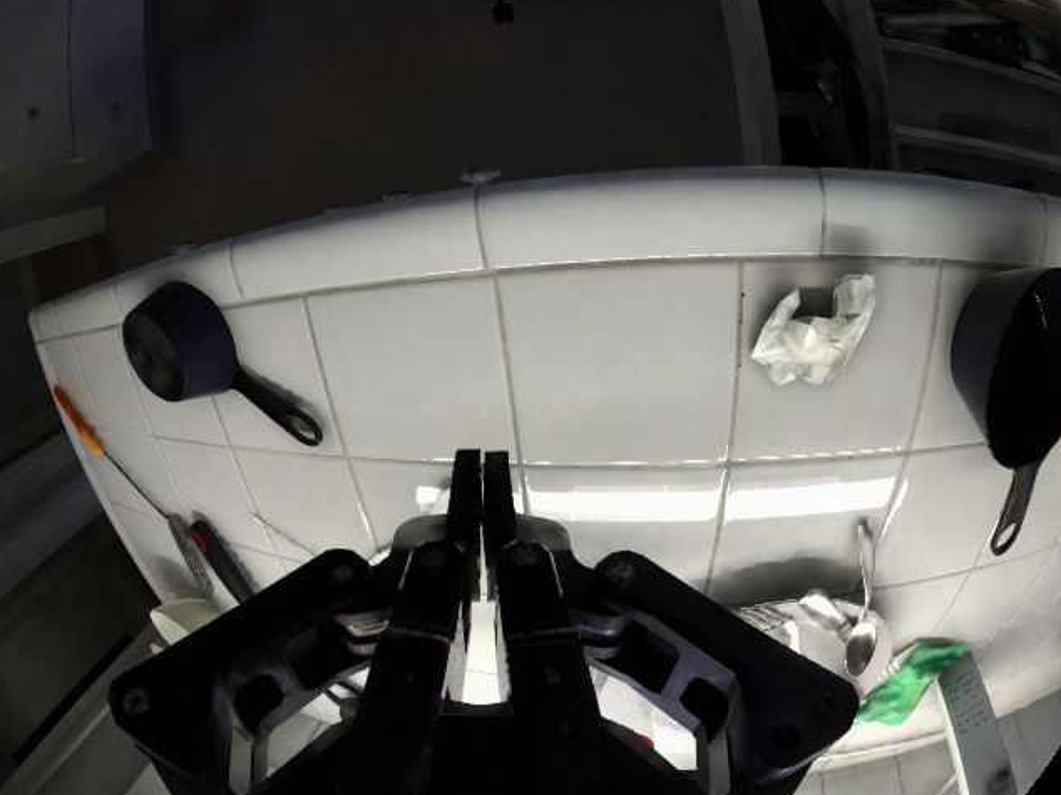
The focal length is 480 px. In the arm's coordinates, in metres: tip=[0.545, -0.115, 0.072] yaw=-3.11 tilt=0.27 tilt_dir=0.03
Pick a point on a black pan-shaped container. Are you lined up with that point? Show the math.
Black pan-shaped container: pixel (1013, 342)
Going straight down, the gripper lands at: (543, 353)
Gap right in the image ≈ 0.252 m
Gap up in the image ≈ 0.040 m
Image right, in the arm's axes = (cos(yaw), sin(yaw)) = (cos(-3.11), sin(-3.11)) = (-1.000, -0.032)
Image up, in the arm's axes = (-sin(yaw), cos(yaw)) = (0.032, -1.000)
Move = gap right * image right + gap up * image up = 0.252 * (-1.000, -0.032) + 0.040 * (0.032, -1.000) = (-0.251, -0.048) m
New position = tip + move = (0.545, -0.115) + (-0.251, -0.048) = (0.294, -0.163) m
Distance to move = sqrt((-0.251)^2 + (-0.048)^2) = 0.256 m
Lined up (within 0.02 m)? 0.256 >= 0.02, so no
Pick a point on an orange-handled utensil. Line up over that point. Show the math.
Orange-handled utensil: pixel (183, 546)
Going straight down, the gripper lands at: (543, 353)
Gap right in the image ≈ -0.349 m
Gap up in the image ≈ -0.242 m
Image right, in the arm's axes = (cos(yaw), sin(yaw)) = (cos(-3.11), sin(-3.11)) = (-1.000, -0.032)
Image up, in the arm's axes = (-sin(yaw), cos(yaw)) = (0.032, -1.000)
Move = gap right * image right + gap up * image up = -0.349 * (-1.000, -0.032) + (-0.242) * (0.032, -1.000) = (0.341, 0.253) m
New position = tip + move = (0.545, -0.115) + (0.341, 0.253) = (0.886, 0.138) m
Distance to move = sqrt(0.341^2 + 0.253^2) = 0.425 m
Lined up before moving (within 0.02 m)? 0.425 >= 0.02, so no
